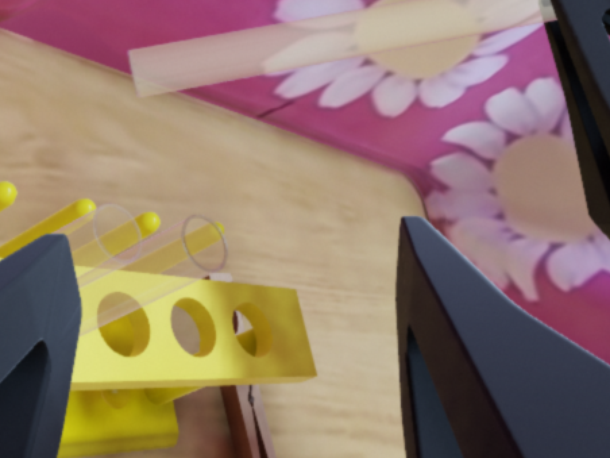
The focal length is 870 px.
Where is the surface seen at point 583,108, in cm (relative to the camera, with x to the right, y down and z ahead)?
(8.6, -3.7, 26.6)

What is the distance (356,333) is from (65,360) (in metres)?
0.46

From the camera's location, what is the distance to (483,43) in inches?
20.03

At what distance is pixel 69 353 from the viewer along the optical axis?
0.12m

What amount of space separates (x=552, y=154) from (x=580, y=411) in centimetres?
60.0

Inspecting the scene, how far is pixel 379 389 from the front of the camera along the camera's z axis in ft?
1.84

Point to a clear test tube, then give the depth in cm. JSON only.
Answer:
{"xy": [525, 7], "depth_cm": 24.9}

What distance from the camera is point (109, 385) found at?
0.916 ft

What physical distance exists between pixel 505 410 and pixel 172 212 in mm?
416

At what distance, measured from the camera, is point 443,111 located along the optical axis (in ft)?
1.97

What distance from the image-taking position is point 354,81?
1.791ft

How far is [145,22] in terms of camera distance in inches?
18.33

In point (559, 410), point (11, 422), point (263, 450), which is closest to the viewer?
point (559, 410)

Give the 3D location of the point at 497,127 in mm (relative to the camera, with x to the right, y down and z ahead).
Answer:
(144, -76, 646)

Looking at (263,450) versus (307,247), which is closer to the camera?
(263,450)

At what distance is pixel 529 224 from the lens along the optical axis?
0.65 m

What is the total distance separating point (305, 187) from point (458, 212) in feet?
0.54

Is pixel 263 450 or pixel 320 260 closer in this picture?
pixel 263 450
